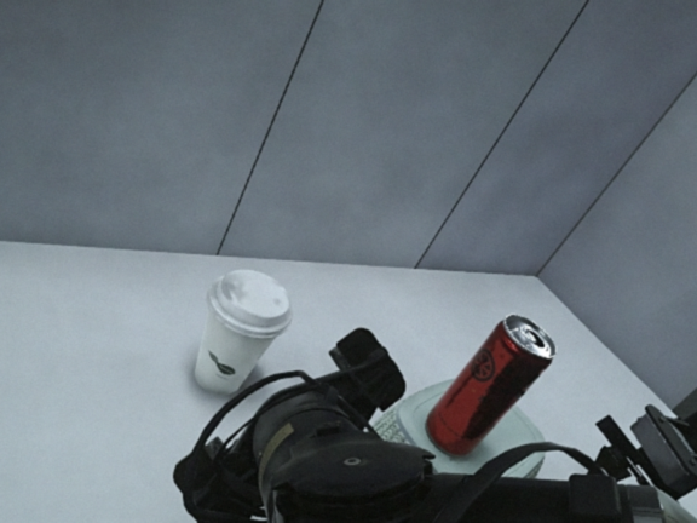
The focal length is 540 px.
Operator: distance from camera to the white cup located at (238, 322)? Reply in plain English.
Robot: From where the picture was taken, the white cup located at (238, 322) is about 52.9 cm away.
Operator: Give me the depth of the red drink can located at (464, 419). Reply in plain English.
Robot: In camera coordinates, the red drink can located at (464, 419) has a depth of 50.1 cm.
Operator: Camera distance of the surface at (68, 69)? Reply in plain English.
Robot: The surface at (68, 69) has a depth from the camera of 55.7 cm.
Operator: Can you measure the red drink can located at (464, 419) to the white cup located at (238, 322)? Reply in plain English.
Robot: As the crow flies, the red drink can located at (464, 419) to the white cup located at (238, 322) is 23.4 cm.
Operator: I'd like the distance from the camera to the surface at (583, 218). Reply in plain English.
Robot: From the viewpoint of this photo, the surface at (583, 218) is 119.6 cm away.
